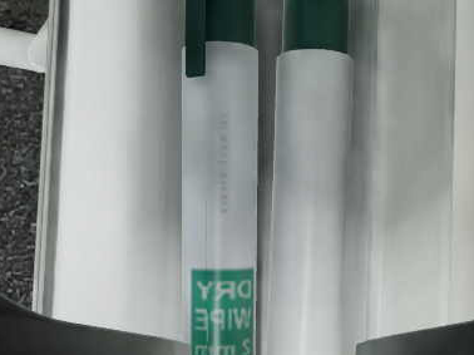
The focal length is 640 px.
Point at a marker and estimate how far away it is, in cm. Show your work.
Location: (213, 254)
Edge pixels: (181, 221), (256, 221)
Apparent size = 256 - 181 = 75 px
Actual size ≈ 1.7 cm
Distance from the camera = focal length * actual size / apparent size = 640 * 1.7 / 75 = 14.5 cm
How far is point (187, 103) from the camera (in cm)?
14.5
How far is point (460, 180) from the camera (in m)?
0.540
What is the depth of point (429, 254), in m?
0.159
